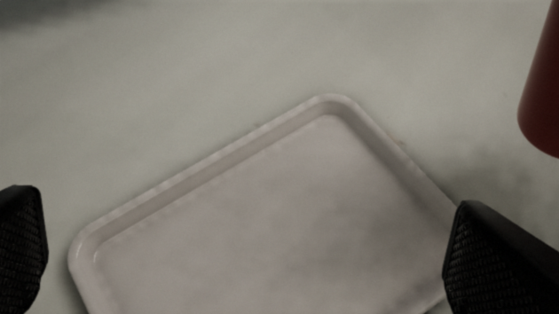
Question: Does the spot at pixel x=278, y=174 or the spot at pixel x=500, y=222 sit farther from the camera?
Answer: The spot at pixel x=278, y=174

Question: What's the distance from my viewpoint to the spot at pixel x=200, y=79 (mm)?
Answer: 494mm

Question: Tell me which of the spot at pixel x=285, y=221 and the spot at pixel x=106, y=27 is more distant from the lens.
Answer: The spot at pixel x=106, y=27

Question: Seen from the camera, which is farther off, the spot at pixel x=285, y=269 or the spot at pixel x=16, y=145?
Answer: The spot at pixel x=16, y=145

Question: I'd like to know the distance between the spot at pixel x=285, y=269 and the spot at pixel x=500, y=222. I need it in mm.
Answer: 290mm

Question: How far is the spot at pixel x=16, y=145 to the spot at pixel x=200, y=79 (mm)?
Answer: 170mm

